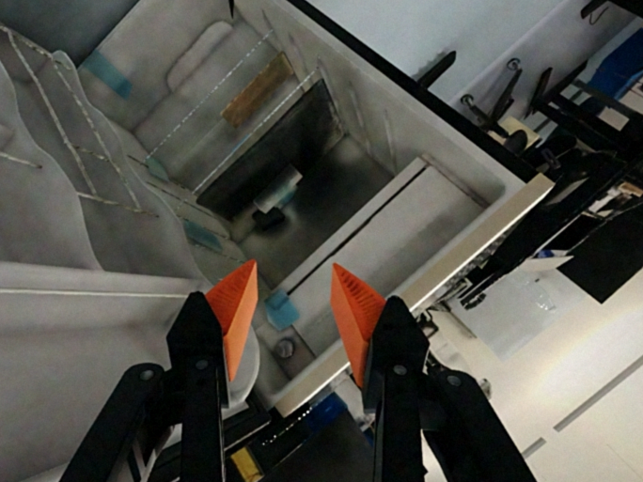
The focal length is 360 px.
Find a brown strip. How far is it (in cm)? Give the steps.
Location: (237, 105)
Endpoints: (228, 121), (288, 61)
Apparent size = sqrt((288 - 228)**2 + (121 - 61)**2) = 85 px
Real size ~ 18.6 cm
Depth = focal length * real size / apparent size = 360 * 18.6 / 85 = 78.8 cm
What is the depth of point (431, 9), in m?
1.408
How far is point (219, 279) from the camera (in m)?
0.642
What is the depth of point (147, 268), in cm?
49.1
